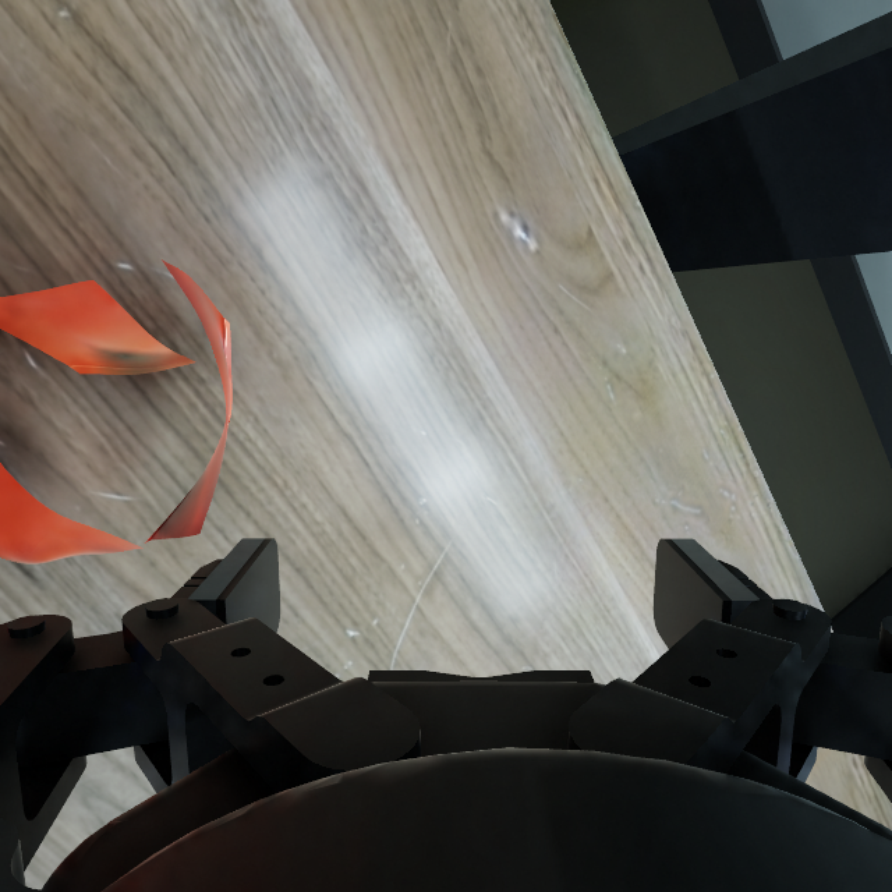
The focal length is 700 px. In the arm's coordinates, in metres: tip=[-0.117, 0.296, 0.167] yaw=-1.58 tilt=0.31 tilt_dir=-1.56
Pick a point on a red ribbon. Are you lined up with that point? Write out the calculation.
Red ribbon: pixel (105, 336)
Going straight down, the gripper lands at: (342, 443)
Offset right in the image ~ -0.087 m
Offset up in the image ~ 0.052 m
Image right, in the arm's axes = (cos(yaw), sin(yaw)) = (cos(-1.58), sin(-1.58)) = (-0.009, -1.000)
Image up, in the arm's axes = (-sin(yaw), cos(yaw)) = (1.000, -0.009)
Move = offset right * image right + offset up * image up = -0.087 * (-0.009, -1.000) + 0.052 * (1.000, -0.009) = (0.053, 0.087) m
Target = tip + move = (-0.117, 0.296) + (0.053, 0.087) = (-0.064, 0.383) m
Distance to move = sqrt(0.053**2 + 0.087**2) = 0.102 m
Lined up (within 0.02 m)? 0.102 >= 0.02, so no
